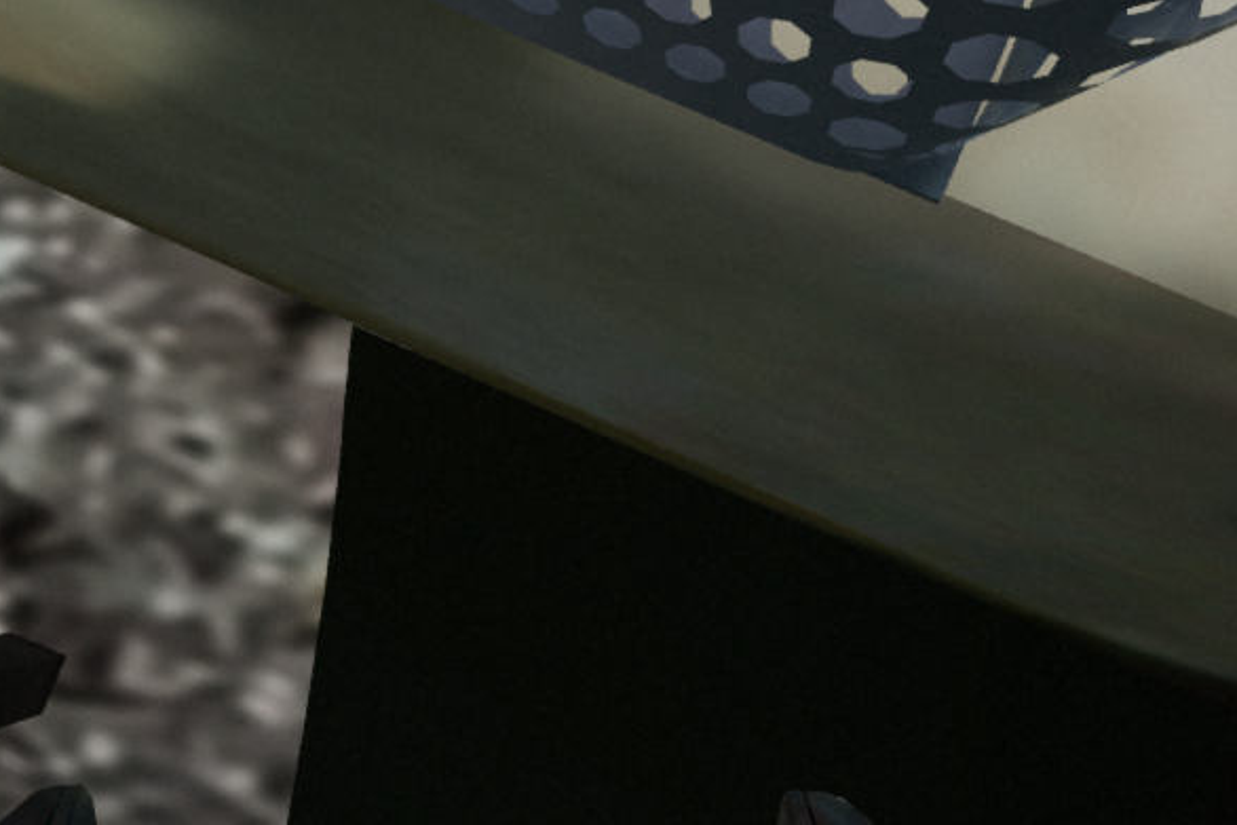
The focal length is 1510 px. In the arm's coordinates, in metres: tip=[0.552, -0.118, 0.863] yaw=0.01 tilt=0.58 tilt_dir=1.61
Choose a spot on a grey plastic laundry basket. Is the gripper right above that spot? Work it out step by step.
Grey plastic laundry basket: pixel (955, 49)
Where the gripper would land: (473, 587)
Error right in the picture ≈ 0.107 m
Error up in the picture ≈ 0.132 m
Picture right, in the arm's axes = (cos(yaw), sin(yaw)) = (cos(0.01), sin(0.01)) = (1.000, 0.010)
Picture up, in the arm's axes = (-sin(yaw), cos(yaw)) = (-0.010, 1.000)
Move = error right × picture right + error up × picture up = 0.107 × (1.000, 0.010) + 0.132 × (-0.010, 1.000) = (0.106, 0.133) m
Goal = tip + move = (0.552, -0.118) + (0.106, 0.133) = (0.658, 0.015) m
Distance to move = √(0.106² + 0.133²) = 0.170 m
Lined up (within 0.02 m)? 0.170 ≥ 0.02, so no
